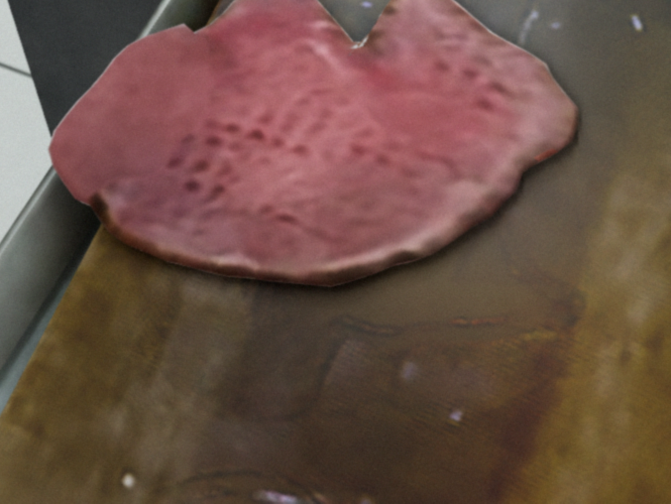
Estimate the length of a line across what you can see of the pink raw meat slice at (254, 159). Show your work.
Real size ≈ 15.9 cm
Edge pixels: (102, 223), (521, 47)
Size in the image = √((521 − 102)² + (223 − 47)²) = 454 px
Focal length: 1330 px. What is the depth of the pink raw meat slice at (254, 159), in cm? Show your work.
Depth = focal length × real size / size in the image = 1330 × 15.9 / 454 = 46.6 cm
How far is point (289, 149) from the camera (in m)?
0.452
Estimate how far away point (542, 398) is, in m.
0.402
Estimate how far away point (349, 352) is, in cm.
41.7
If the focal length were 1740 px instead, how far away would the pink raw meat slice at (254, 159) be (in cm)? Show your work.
Depth = focal length × real size / size in the image = 1740 × 15.9 / 454 = 60.9 cm
